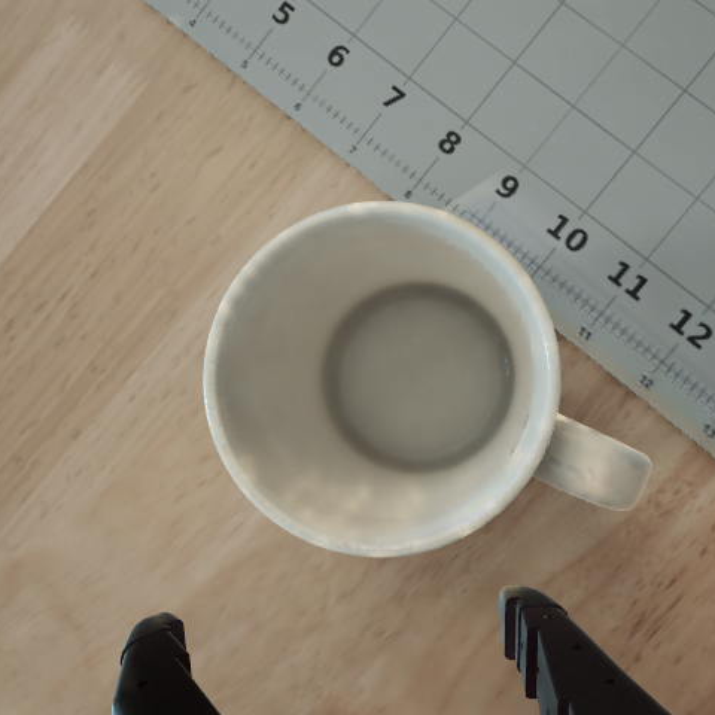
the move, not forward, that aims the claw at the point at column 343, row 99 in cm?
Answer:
2.7 cm left / 9.8 cm up
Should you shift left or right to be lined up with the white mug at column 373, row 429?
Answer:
left
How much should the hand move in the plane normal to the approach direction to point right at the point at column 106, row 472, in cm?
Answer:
11.4 cm left / 3.2 cm down
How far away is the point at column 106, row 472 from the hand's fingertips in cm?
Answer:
around 17.3 cm
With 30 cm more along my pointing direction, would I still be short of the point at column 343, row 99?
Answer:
no
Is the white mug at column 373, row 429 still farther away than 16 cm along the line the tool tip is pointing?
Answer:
no
